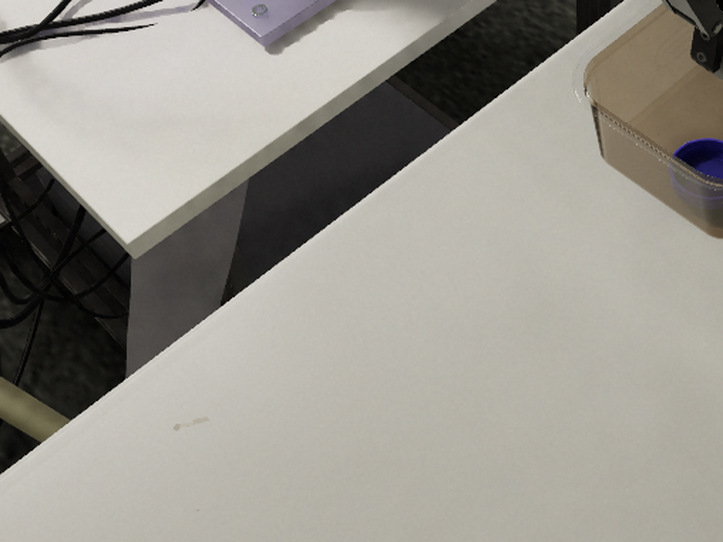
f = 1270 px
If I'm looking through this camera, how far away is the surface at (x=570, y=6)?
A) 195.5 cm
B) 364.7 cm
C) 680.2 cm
A
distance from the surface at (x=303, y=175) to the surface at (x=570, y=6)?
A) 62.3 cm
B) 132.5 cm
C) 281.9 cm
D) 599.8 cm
A
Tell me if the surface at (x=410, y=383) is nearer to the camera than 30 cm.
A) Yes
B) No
B
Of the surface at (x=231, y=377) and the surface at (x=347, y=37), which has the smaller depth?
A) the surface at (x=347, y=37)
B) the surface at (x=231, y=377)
B
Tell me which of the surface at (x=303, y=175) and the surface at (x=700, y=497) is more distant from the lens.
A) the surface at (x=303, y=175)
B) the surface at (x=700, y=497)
A
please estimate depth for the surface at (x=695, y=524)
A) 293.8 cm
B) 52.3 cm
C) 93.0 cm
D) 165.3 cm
B
